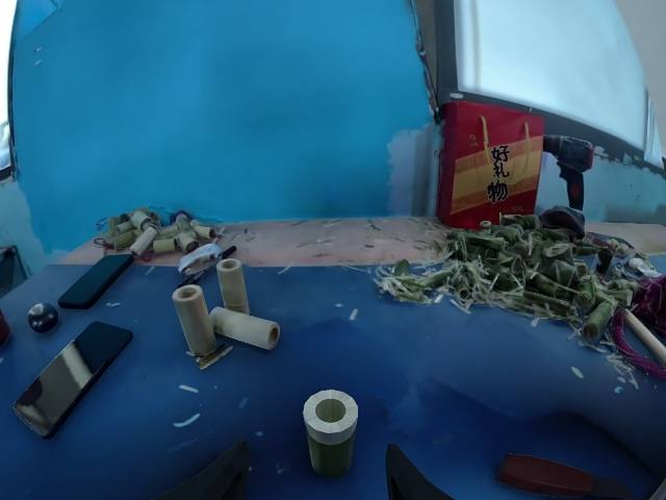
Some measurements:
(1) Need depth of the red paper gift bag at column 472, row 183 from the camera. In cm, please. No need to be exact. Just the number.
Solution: 51
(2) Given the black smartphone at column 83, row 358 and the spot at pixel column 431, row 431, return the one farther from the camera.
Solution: black smartphone at column 83, row 358
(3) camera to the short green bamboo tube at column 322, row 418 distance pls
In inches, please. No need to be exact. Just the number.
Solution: 5
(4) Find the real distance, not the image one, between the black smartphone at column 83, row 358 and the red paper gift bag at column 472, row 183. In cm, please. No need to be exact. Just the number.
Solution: 65
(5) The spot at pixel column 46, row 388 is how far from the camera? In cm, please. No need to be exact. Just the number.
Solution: 15
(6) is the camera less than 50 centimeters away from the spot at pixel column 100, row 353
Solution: Yes.
